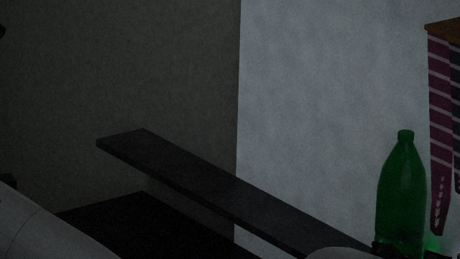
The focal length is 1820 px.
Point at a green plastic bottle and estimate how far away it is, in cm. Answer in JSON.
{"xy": [399, 194], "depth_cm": 334.3}
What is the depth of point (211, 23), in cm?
390.2
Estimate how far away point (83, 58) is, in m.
4.355
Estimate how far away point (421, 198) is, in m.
3.357
